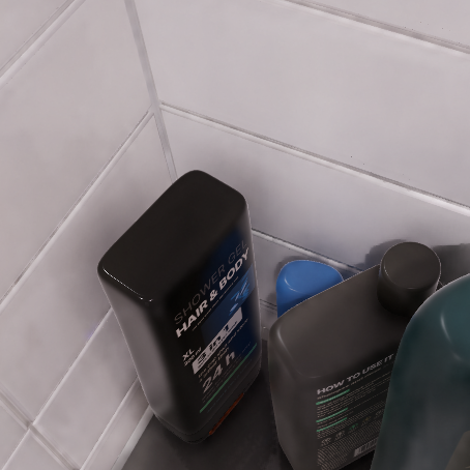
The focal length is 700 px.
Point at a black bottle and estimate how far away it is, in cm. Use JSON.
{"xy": [171, 307], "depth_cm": 28.8}
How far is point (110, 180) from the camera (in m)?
0.305
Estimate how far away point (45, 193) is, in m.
0.265
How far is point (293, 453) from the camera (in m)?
0.374
